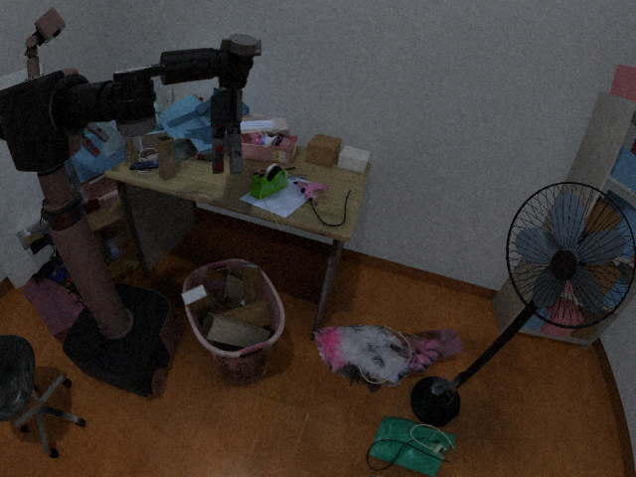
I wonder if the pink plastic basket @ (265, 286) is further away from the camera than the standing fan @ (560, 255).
yes
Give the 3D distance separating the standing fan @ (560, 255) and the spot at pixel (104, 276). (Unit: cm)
147
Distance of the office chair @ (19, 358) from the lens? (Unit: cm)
58
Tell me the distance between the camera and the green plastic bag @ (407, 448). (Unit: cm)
103
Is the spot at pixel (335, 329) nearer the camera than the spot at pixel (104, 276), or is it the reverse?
spot at pixel (104, 276)
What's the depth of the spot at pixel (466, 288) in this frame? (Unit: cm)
193
